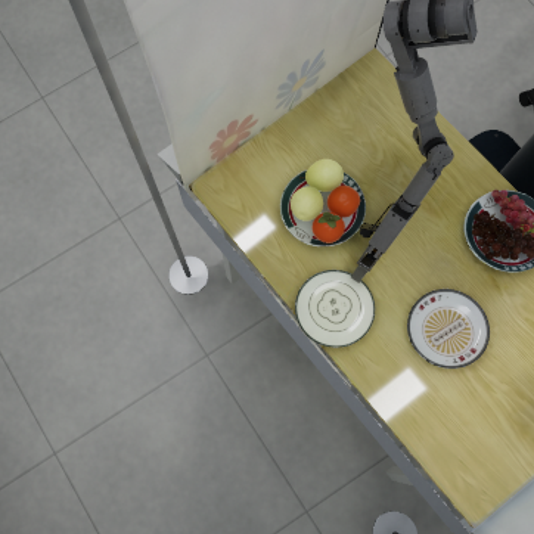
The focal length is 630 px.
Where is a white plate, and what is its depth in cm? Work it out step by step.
Pixel: (337, 320)
Edges: (295, 309), (374, 309)
Size in the image = 374 − 295 = 79 px
Actual size ≈ 17.7 cm
Distance from the camera = focal length × actual size ÷ size in the image = 630 × 17.7 ÷ 79 = 141.2 cm
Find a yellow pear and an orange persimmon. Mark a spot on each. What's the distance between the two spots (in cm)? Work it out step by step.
Yellow pear: pixel (301, 198), depth ≈ 141.0 cm
Orange persimmon: pixel (323, 230), depth ≈ 140.1 cm
Difference across the image ≈ 8.8 cm
Depth difference = 141.0 − 140.1 = 0.9 cm
Straight-line distance = √(difference across the image² + depth difference²) = √(8.8² + 0.9²) = 8.8 cm
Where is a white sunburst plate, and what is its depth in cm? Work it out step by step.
Pixel: (455, 326)
Edges: (407, 328), (489, 328)
Size in the image = 489 − 407 = 82 px
Actual size ≈ 17.9 cm
Distance from the camera = focal length × actual size ÷ size in the image = 630 × 17.9 ÷ 82 = 137.5 cm
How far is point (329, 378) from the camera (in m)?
1.451
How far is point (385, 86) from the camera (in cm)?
155.8
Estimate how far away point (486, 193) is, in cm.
147.5
